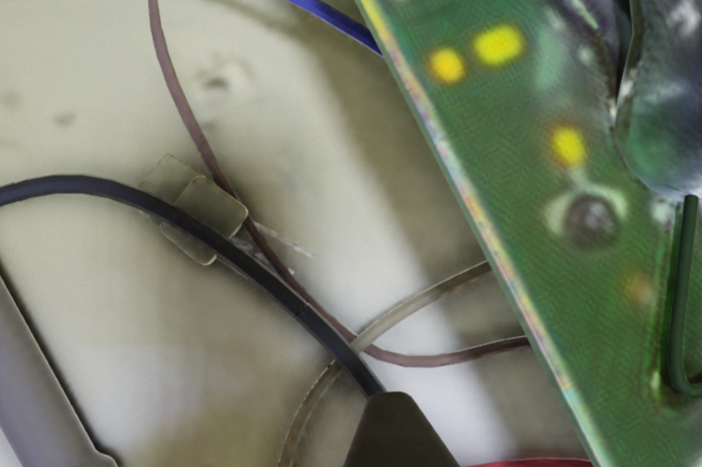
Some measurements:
**i need the depth for the point at (x=121, y=186)
In cm, please.**
15.3 cm

**i need the depth for the grey wire seen at (x=418, y=303)
In cm, please.**
15.2 cm

**i need the depth for the grey multimeter probe seen at (x=37, y=416)
In cm, please.**
14.4 cm

**i need the depth for the purplish wire seen at (x=167, y=69)
In cm, please.**
15.8 cm

**Which way to the grey multimeter probe seen at (x=37, y=416) from the tool tip, left or right?**
Left

**If the jaws kept going straight ahead, would they pass within 2 cm of the purplish wire seen at (x=167, y=69)?**
Nope

**Could you work out how far sideways the hand needs to shift to line up with the grey wire seen at (x=418, y=303) in cm?**
0.6 cm to the right

